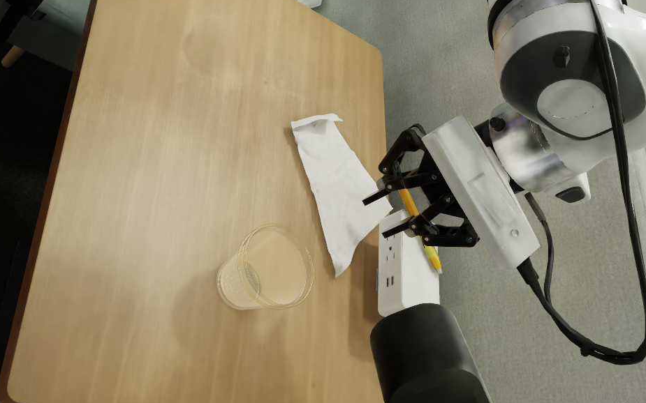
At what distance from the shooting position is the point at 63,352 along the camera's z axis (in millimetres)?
589

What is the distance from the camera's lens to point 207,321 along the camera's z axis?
69.9cm

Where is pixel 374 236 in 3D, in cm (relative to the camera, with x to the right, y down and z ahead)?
(7.4, 5.1, 92.5)

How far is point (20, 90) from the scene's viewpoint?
1.458 m

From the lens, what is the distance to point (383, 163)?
0.670 metres

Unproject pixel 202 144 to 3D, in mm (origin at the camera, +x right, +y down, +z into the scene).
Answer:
(-147, -69, 781)

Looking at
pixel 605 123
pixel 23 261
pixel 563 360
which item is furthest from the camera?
pixel 23 261

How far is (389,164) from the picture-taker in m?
0.667

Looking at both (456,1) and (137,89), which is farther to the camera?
(456,1)

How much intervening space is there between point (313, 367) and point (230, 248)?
0.572 feet

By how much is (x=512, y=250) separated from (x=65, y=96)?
1296 millimetres

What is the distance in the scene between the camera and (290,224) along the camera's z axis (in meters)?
0.828

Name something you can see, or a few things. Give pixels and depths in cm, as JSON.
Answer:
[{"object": "white cloth", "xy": [336, 174], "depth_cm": 90.2}, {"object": "clear cup", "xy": [283, 276], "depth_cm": 73.4}]

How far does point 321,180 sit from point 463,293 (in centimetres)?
26.4

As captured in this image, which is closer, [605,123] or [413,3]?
[605,123]

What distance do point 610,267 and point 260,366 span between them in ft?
1.424

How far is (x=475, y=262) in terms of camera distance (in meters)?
0.929

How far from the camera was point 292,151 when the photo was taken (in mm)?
879
